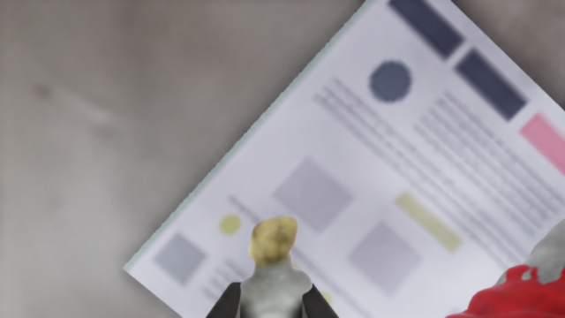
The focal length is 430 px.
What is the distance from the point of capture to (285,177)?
14.5 centimetres

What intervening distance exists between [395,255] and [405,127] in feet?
0.149

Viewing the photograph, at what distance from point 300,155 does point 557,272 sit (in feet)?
0.256

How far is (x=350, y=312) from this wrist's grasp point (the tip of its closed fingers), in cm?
5.4

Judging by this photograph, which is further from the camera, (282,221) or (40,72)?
(40,72)

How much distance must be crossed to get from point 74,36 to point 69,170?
0.045 metres

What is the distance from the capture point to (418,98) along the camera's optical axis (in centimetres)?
14.2

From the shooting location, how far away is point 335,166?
0.475 feet

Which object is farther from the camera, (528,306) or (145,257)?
(145,257)

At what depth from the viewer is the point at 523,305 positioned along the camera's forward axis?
97 mm

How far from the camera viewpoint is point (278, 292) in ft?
0.317

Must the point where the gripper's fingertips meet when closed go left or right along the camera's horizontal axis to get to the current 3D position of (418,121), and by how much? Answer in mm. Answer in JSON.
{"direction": "right", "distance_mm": 48}

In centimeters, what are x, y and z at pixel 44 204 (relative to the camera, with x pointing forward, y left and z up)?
(14.8, 8.2, -1.6)

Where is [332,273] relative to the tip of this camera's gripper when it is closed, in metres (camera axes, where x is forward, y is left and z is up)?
(0.040, -0.021, -0.004)

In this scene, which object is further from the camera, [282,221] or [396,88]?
[396,88]

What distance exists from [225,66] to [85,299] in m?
0.098

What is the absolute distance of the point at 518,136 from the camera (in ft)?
0.476

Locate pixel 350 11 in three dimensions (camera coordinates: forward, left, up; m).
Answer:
(0.140, -0.022, 0.048)

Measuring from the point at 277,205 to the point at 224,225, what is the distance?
20 mm

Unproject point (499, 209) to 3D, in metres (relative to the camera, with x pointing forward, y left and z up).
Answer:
(0.149, -0.076, -0.018)

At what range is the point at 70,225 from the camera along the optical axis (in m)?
0.149

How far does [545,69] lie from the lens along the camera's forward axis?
0.475 ft

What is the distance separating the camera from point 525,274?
10.5 cm

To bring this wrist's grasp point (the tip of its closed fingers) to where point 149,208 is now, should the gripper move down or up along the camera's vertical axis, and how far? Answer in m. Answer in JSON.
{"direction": "up", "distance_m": 0.019}

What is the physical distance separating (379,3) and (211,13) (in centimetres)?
5.4
